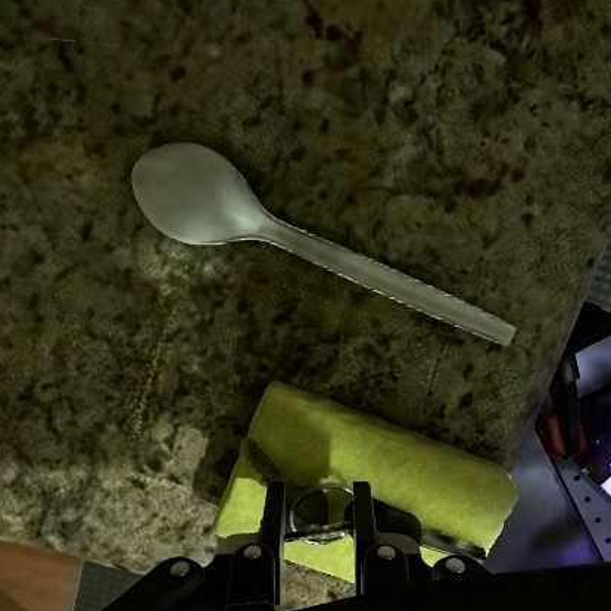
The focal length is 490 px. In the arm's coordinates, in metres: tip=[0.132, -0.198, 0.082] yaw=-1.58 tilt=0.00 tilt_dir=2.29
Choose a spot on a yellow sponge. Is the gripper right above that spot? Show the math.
Yellow sponge: pixel (449, 505)
Going straight down, the gripper lands at: (320, 476)
Gap right in the image ≈ 0.054 m
Gap up in the image ≈ -0.014 m
Image right, in the arm's axes = (cos(yaw), sin(yaw)) = (cos(-1.58), sin(-1.58)) = (-0.009, -1.000)
Image up, in the arm's axes = (-sin(yaw), cos(yaw)) = (1.000, -0.009)
Move = gap right * image right + gap up * image up = 0.054 * (-0.009, -1.000) + (-0.014) * (1.000, -0.009) = (-0.014, -0.054) m
Target = tip + move = (0.132, -0.198) + (-0.014, -0.054) = (0.118, -0.252) m
Distance to move = sqrt((-0.014)^2 + (-0.054)^2) = 0.056 m
Lined up (within 0.02 m)? 0.056 >= 0.02, so no
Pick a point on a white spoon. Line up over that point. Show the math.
White spoon: pixel (199, 196)
Going straight down, the gripper lands at: (320, 476)
Gap right in the image ≈ -0.045 m
Gap up in the image ≈ 0.112 m
Image right, in the arm's axes = (cos(yaw), sin(yaw)) = (cos(-1.58), sin(-1.58)) = (-0.009, -1.000)
Image up, in the arm's axes = (-sin(yaw), cos(yaw)) = (1.000, -0.009)
Move = gap right * image right + gap up * image up = -0.045 * (-0.009, -1.000) + 0.112 * (1.000, -0.009) = (0.112, 0.044) m
Target = tip + move = (0.132, -0.198) + (0.112, 0.044) = (0.244, -0.154) m
Distance to move = sqrt(0.112^2 + 0.044^2) = 0.120 m
Lined up before the move (within 0.02 m)? 0.120 >= 0.02, so no
